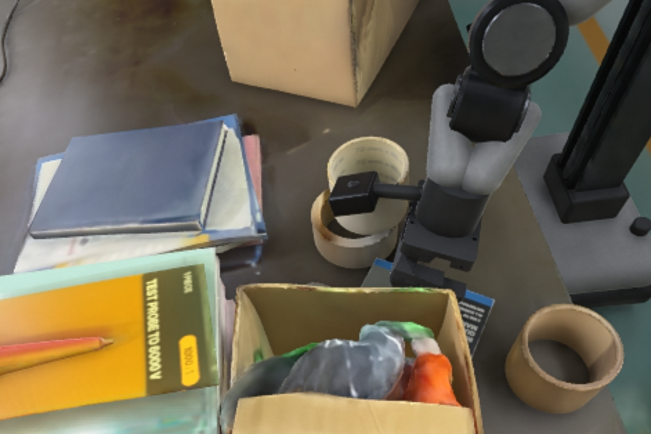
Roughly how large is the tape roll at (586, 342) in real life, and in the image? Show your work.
Physical size ~ 11.1 cm
Opposite edges: (519, 399), (602, 316)
Apparent size = sqrt((602 - 519)**2 + (399 - 316)**2) = 117 px
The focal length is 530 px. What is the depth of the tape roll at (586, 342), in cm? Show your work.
Depth = focal length * physical size / apparent size = 530 * 11.1 / 117 = 50.3 cm
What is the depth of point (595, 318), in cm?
49.6
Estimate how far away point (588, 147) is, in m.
1.108
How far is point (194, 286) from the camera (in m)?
0.451
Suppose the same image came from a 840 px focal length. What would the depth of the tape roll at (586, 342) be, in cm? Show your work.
Depth = focal length * physical size / apparent size = 840 * 11.1 / 117 = 79.7 cm
